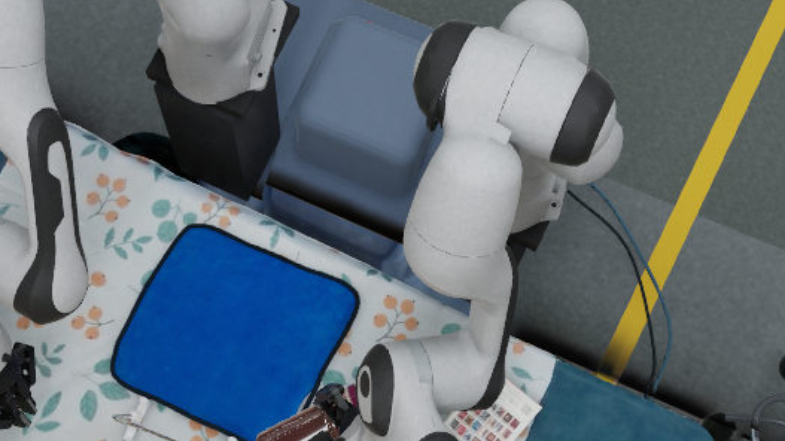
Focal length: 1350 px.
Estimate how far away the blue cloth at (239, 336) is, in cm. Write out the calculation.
Actual span ~ 30.5 cm
Edges: (141, 289), (322, 377)
Span in the image = sqrt((322 - 141)**2 + (377 - 289)**2) = 201 px
Distance = focal length * actual span / span in the image = 1350 * 30.5 / 201 = 204.9 cm
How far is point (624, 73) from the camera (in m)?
2.958
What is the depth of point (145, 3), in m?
2.993
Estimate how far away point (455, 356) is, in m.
1.625
